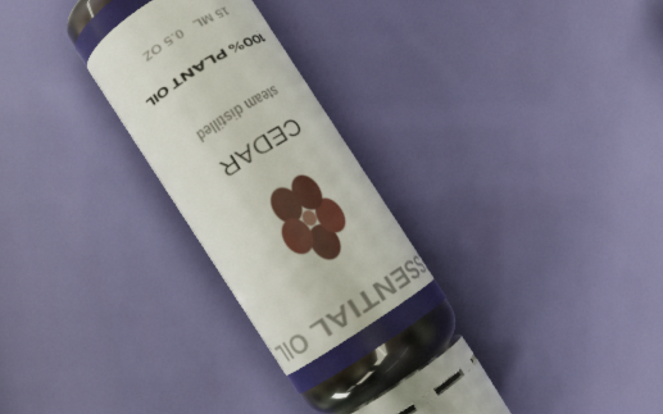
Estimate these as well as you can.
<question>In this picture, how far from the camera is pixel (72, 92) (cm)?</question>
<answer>Somewhere near 17.5 centimeters.</answer>
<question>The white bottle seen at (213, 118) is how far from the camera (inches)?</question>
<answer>Around 5.7 inches.</answer>
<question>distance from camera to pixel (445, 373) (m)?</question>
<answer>0.145 meters from the camera.</answer>
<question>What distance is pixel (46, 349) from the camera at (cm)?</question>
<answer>18.0 centimeters, roughly.</answer>
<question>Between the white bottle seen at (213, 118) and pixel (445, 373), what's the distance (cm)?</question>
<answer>I get 4.4 centimeters.</answer>
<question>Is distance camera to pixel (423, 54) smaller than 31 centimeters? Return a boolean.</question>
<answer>True</answer>
